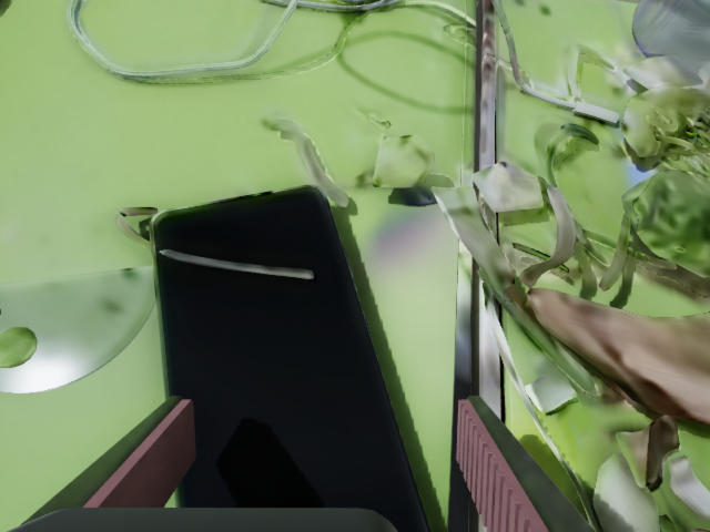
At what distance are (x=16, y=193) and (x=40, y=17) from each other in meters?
0.139

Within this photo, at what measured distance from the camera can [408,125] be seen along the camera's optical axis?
0.752 ft

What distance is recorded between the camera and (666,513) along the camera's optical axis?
6.03 inches

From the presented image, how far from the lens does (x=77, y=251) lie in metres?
0.184

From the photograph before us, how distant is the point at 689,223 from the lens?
0.179 m

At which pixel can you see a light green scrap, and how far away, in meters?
[411,151], 0.191 meters

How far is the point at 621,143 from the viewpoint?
0.776 ft

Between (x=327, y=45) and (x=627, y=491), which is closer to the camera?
(x=627, y=491)

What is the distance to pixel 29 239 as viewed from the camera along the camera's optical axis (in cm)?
18.5

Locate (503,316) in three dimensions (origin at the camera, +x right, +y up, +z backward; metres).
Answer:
(0.071, -0.024, -0.190)

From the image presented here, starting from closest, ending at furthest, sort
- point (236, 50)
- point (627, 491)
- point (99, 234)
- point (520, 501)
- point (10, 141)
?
point (520, 501) < point (627, 491) < point (99, 234) < point (10, 141) < point (236, 50)

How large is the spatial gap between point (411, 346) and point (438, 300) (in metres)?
0.026

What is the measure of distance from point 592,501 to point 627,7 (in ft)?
1.110

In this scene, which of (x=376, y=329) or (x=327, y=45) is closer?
(x=376, y=329)

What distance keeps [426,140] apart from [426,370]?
12.9 centimetres

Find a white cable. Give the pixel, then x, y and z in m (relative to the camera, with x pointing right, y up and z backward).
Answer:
(281,24), at (-0.041, 0.136, -0.224)

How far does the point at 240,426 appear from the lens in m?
0.141

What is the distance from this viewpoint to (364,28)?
26.5 centimetres

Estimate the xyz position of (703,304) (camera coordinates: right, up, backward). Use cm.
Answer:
(16.9, -1.9, -19.3)
